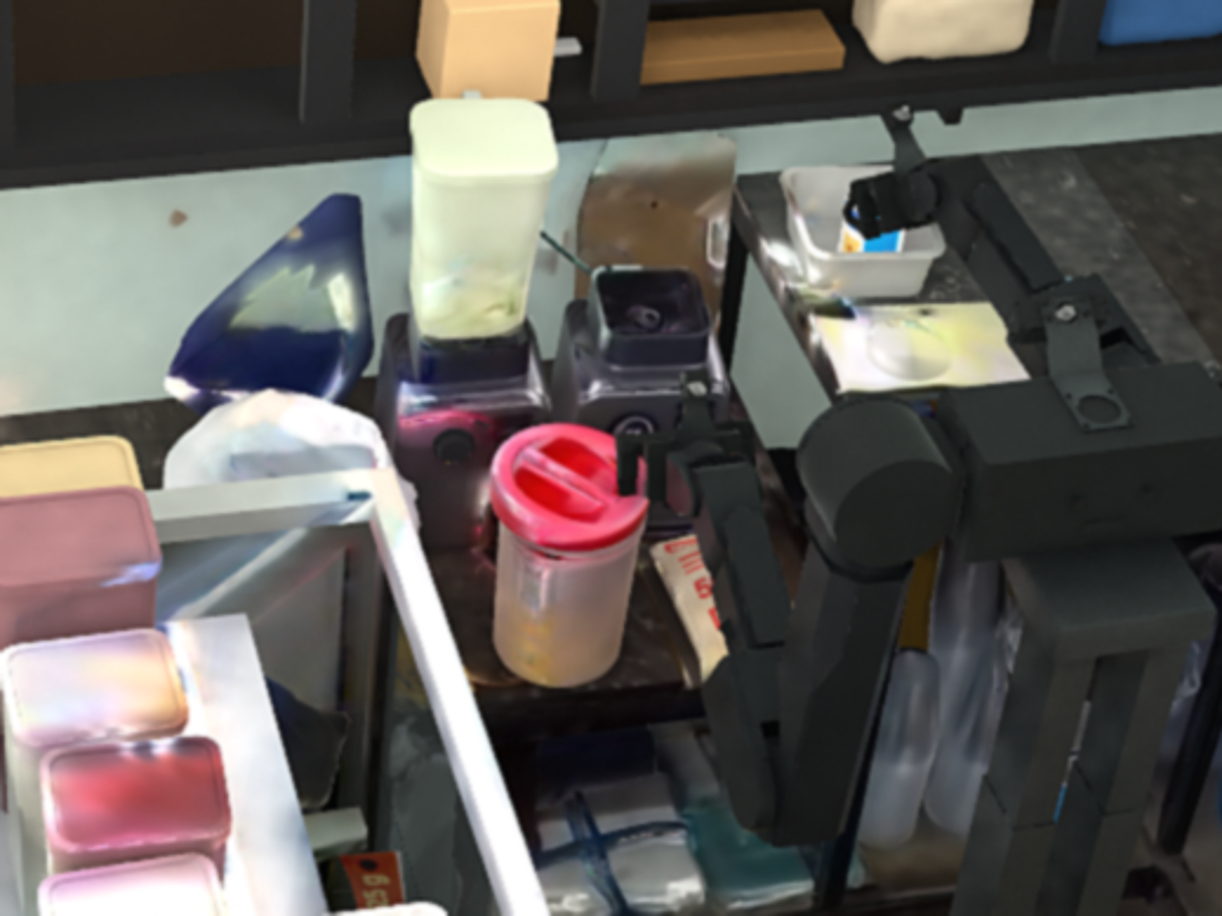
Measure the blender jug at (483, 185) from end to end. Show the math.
True span ≈ 25.4 cm
Edge pixels: (483, 99), (483, 336)
Span in the image = 336 - 99 = 237 px
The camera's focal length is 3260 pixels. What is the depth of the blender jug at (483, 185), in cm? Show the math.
Depth = focal length * true span / span in the image = 3260 * 25.4 / 237 = 349.4 cm
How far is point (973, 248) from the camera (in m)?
3.48
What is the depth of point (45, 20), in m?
3.40
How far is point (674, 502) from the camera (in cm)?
328.4
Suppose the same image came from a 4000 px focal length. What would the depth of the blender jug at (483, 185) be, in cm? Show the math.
Depth = focal length * true span / span in the image = 4000 * 25.4 / 237 = 428.7 cm
